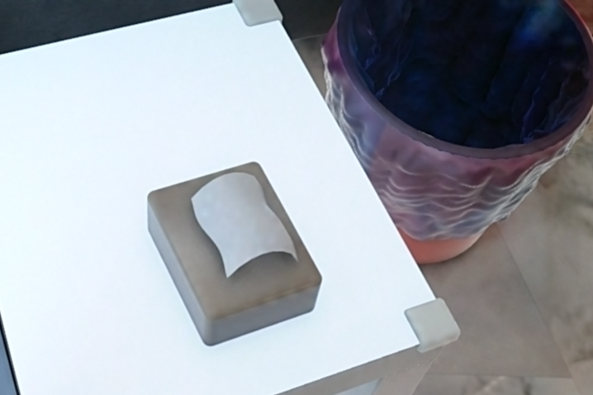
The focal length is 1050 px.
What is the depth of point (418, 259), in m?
1.19
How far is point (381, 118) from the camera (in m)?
0.97
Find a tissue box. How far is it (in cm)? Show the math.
Pixel: (245, 230)
Edges: (197, 177), (270, 326)
Size in pixels = sqrt((270 - 197)^2 + (326 - 177)^2) = 166 px
Real size ≈ 11.8 cm
Depth = focal length * real size / size in pixels = 1050 * 11.8 / 166 = 74.6 cm
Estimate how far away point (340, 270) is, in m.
0.79
